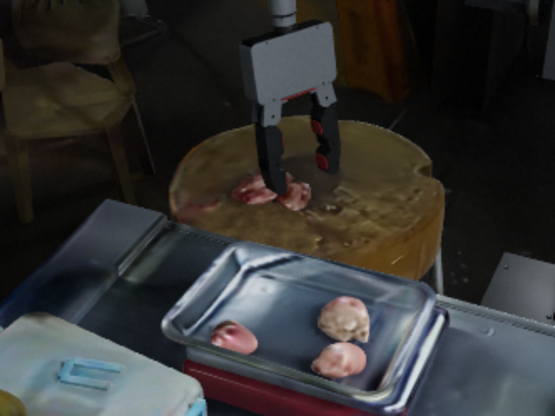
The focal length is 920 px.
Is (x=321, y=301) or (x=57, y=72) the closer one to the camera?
(x=321, y=301)

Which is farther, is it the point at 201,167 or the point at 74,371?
the point at 201,167

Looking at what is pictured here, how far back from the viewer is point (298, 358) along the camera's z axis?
1376 mm

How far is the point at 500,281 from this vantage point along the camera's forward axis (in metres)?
2.32

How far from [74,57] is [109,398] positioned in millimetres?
2293

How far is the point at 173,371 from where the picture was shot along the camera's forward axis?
126.5cm

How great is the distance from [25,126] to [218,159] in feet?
4.03

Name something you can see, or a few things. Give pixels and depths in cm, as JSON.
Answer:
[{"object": "chair", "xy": [34, 104], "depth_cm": 323.9}]

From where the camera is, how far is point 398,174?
6.744 feet

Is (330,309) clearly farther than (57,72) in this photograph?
No

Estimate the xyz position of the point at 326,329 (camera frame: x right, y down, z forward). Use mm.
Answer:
(75, 185, 1393)

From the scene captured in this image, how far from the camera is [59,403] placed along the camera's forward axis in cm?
123.2

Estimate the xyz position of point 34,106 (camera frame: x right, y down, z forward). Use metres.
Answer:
(-0.845, -0.353, 3.230)

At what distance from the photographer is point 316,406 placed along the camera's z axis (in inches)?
52.69

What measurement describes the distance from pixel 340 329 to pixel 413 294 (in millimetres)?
144

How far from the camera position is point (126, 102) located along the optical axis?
10.573ft

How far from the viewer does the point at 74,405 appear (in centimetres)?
122.8

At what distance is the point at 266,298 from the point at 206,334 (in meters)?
0.12
